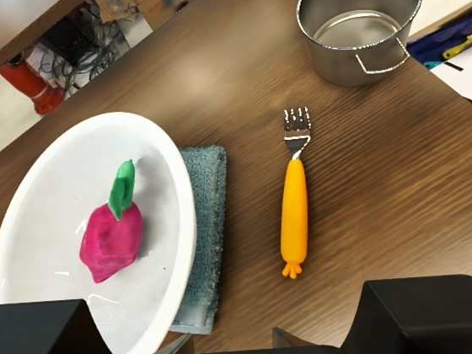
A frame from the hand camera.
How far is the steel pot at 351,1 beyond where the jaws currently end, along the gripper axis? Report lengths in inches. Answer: around 8.2 in
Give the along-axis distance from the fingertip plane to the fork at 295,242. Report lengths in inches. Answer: around 3.6 in
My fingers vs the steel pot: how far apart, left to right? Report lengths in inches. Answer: 5.1 in to the right
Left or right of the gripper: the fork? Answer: right
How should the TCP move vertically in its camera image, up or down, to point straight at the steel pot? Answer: up
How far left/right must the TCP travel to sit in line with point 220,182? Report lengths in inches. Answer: 0.2 in to the left
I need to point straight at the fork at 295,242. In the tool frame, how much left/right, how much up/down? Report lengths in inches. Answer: 2.2 in to the right / 0.6 in down
